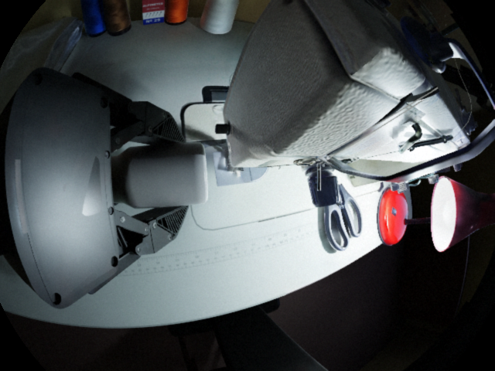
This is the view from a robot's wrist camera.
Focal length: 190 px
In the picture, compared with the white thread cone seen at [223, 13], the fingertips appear lower.
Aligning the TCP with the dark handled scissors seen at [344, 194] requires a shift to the right.
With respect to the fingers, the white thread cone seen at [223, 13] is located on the right.
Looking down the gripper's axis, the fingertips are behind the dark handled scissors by 122 millimetres.
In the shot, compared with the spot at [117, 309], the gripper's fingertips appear higher.
